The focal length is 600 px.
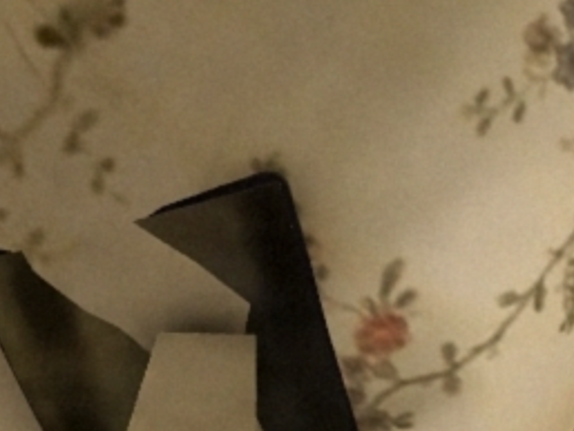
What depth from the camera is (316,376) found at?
150 millimetres

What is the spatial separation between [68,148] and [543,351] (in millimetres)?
144

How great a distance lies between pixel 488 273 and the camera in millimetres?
153

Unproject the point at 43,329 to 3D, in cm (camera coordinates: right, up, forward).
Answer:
(-6.1, -3.1, 14.2)

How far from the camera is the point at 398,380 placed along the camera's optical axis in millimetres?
155

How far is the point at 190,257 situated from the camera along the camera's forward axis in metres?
0.138

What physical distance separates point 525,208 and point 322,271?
0.190 ft

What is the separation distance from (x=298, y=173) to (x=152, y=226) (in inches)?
1.41

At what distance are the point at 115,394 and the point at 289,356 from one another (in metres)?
0.047

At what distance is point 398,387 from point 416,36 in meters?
0.091

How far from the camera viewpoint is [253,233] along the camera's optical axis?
13.7cm

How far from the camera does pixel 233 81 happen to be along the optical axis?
0.436 feet

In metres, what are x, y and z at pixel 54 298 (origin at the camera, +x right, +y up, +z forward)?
(-0.057, -0.022, 0.140)

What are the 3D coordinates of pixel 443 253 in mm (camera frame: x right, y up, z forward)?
(40, -10, 149)

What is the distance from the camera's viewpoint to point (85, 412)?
0.493 feet

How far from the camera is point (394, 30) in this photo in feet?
0.443

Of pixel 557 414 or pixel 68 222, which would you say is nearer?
pixel 68 222

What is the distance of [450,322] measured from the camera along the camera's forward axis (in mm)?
153
